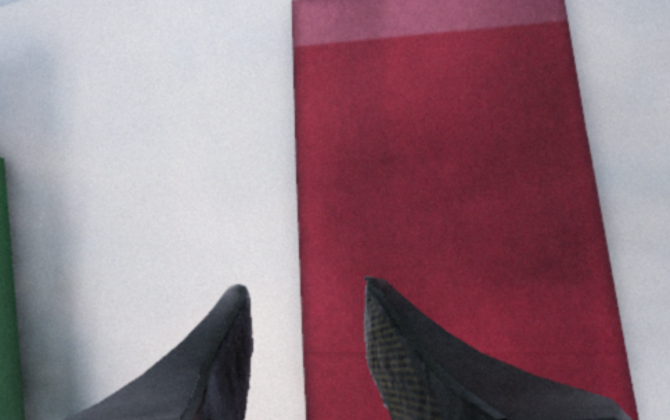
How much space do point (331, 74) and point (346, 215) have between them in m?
0.06

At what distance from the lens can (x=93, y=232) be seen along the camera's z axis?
183 millimetres

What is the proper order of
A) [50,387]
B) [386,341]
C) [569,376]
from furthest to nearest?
1. [50,387]
2. [569,376]
3. [386,341]

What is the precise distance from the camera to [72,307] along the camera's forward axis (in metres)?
0.18

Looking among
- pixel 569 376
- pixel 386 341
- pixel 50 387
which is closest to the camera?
pixel 386 341

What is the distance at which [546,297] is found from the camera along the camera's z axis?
0.16 meters

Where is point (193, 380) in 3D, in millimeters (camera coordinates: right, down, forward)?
(-26, 31, 70)

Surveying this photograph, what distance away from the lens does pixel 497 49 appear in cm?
16.7

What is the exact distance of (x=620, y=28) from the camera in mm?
169

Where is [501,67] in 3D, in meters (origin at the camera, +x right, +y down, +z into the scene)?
(0.070, -0.061, 0.167)

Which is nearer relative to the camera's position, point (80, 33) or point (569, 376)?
point (569, 376)

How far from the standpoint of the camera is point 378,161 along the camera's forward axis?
169 mm

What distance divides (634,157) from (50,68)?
0.905 feet

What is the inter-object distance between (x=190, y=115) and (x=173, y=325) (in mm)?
100

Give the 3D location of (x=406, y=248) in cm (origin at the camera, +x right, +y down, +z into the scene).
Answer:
(2.9, 1.6, 16.7)

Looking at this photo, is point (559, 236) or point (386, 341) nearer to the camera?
point (386, 341)

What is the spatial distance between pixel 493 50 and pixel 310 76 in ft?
0.26

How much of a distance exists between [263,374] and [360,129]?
0.12m

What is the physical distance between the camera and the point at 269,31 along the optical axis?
18.0cm

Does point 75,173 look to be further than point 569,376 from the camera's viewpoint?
Yes

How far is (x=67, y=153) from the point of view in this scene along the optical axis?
0.611 ft

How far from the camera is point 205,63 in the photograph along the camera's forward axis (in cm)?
18.2

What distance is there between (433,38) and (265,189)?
10.0 centimetres
